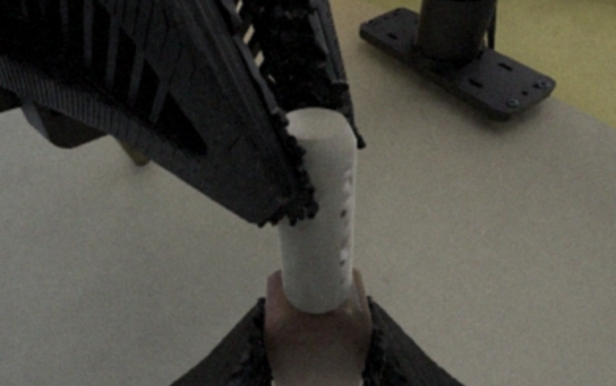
The point at 340,293 and the point at 580,299: how much farther off is the second one? In cm, please. Reply in plain English. Just about 12.3 cm.
Can you tell how far the point at 26,274 is from the camera? In cm, please. Reply in plain English. Depth: 23.6 cm.
Measure the point at 340,293 to the point at 26,274, straight line. In cm, please. Reply in plain English. Looks like 27.6 cm.
What depth would a depth sensor at the camera report for the point at 67,220? In cm, please. Reply in plain English. It's 26.4 cm away.
From this vantage point, how far off is the point at 204,217? In cm, please. Reply in plain English. Close to 25.4 cm.
What's the depth to the point at 149,206? In cm, please. Reply in plain English. 26.6 cm, roughly.
